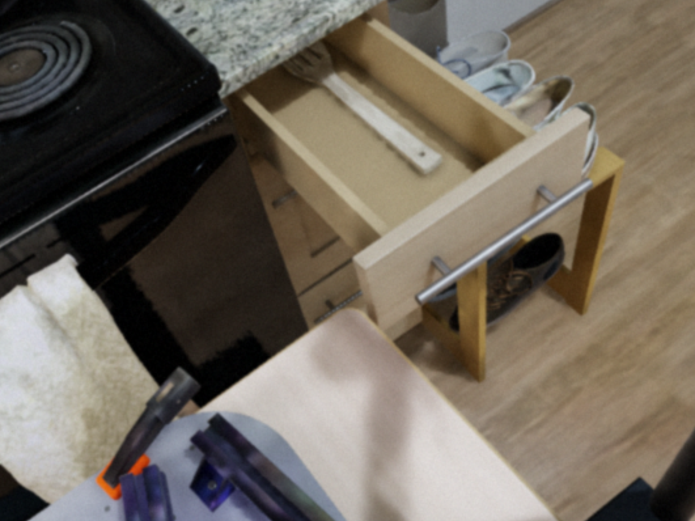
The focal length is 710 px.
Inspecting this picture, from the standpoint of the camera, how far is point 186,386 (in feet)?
1.85

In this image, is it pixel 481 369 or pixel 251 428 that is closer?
pixel 251 428

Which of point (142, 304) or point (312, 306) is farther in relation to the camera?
point (312, 306)

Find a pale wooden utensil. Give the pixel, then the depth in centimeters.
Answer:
[339, 88], 85.2 centimeters

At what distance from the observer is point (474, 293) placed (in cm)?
113.4

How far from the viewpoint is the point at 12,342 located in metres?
0.57

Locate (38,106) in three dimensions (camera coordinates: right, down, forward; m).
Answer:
(-0.282, -0.140, 0.633)

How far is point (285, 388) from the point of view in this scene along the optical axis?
23.32 inches

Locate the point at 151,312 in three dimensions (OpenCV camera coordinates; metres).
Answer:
(-0.218, 0.057, 0.771)

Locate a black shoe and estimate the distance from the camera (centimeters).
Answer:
(532, 263), 142.7 centimeters

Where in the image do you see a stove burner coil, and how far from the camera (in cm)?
(25, 70), 66.6 cm

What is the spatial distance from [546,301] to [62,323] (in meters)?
1.11

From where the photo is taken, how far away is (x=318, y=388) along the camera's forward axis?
588mm

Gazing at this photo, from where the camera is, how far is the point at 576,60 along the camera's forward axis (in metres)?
1.90

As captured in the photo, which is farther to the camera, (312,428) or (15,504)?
(15,504)

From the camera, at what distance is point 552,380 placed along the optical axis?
1393 millimetres

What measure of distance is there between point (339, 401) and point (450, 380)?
2.877 feet

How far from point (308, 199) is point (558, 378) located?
825mm

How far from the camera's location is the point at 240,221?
76.7cm

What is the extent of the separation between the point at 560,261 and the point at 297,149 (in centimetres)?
84.6
